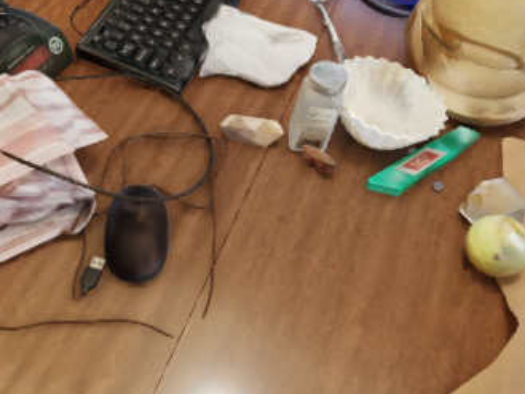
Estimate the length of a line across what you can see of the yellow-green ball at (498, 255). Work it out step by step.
Physical span ≈ 6.4 cm
Edges: (498, 215), (498, 277)
Apparent span = 277 − 215 = 62 px
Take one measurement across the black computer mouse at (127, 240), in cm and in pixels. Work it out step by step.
Physical span ≈ 6.2 cm
Edges: (104, 240), (168, 240)
Apparent span = 168 − 104 = 64 px
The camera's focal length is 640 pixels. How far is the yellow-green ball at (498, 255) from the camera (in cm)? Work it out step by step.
Distance from the camera = focal length × physical span ÷ apparent span = 640 × 6.4 ÷ 62 = 66.1 cm
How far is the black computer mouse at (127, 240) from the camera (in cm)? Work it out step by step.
Distance from the camera = focal length × physical span ÷ apparent span = 640 × 6.2 ÷ 64 = 62.0 cm
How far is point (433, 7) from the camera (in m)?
0.83
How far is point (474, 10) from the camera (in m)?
0.78
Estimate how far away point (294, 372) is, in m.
0.59
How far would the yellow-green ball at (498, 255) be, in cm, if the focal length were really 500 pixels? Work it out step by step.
Distance from the camera = focal length × physical span ÷ apparent span = 500 × 6.4 ÷ 62 = 51.6 cm
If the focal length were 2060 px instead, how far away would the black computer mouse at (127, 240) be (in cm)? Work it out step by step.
Distance from the camera = focal length × physical span ÷ apparent span = 2060 × 6.2 ÷ 64 = 199.6 cm
